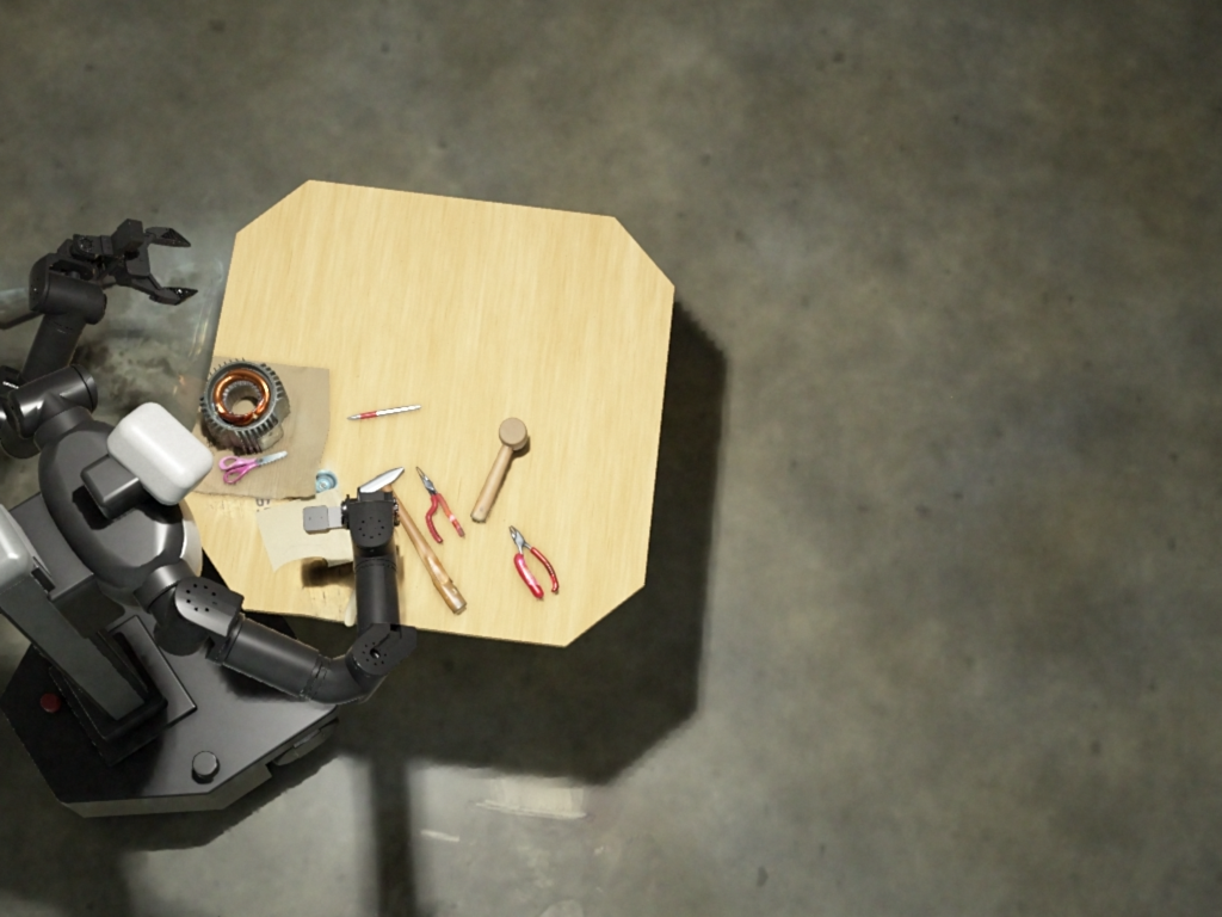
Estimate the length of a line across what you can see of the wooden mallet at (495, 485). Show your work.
Actual size ≈ 21.2 cm
Edges: (483, 521), (518, 419)
Size in pixels = √((518 − 483)² + (521 − 419)²) = 108 px
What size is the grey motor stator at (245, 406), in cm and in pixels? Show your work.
Actual size ≈ 18.7 cm
Edges: (228, 363), (263, 451)
Size in pixels = √((263 − 228)² + (451 − 363)²) = 95 px
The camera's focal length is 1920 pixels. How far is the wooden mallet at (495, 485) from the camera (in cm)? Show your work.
Distance = focal length × actual size / size in pixels = 1920 × 21.2 / 108 = 376.9 cm
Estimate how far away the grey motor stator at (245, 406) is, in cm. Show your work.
Distance = focal length × actual size / size in pixels = 1920 × 18.7 / 95 = 377.9 cm
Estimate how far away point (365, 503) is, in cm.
337.7
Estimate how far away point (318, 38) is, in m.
4.93
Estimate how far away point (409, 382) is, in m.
3.87
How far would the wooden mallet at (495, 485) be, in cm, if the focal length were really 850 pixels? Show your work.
Distance = focal length × actual size / size in pixels = 850 × 21.2 / 108 = 166.9 cm
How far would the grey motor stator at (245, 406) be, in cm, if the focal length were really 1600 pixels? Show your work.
Distance = focal length × actual size / size in pixels = 1600 × 18.7 / 95 = 314.9 cm
